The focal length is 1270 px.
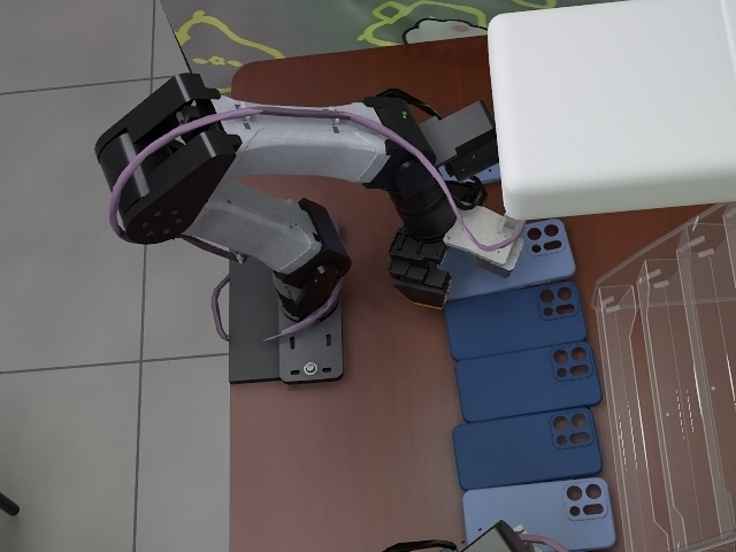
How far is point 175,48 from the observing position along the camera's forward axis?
2.524 m

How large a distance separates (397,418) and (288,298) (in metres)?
0.174

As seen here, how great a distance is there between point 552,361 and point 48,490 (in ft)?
3.687

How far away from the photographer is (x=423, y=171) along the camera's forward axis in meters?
1.204

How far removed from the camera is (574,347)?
4.461ft

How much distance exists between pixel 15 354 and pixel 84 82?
0.583m

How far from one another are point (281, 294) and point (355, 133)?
0.270m

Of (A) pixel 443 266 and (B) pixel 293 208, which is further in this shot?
(A) pixel 443 266

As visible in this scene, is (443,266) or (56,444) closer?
(443,266)

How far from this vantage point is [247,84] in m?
1.568

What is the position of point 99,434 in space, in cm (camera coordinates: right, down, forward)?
(-46.4, 27.3, 218.9)

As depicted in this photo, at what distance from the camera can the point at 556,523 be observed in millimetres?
1282

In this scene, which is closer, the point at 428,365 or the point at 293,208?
the point at 293,208

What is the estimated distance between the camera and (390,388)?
1.376m

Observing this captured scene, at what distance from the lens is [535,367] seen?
1.356 m

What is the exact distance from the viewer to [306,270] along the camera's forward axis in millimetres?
1289

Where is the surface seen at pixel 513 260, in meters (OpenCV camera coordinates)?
(0.151, -0.016, 1.315)
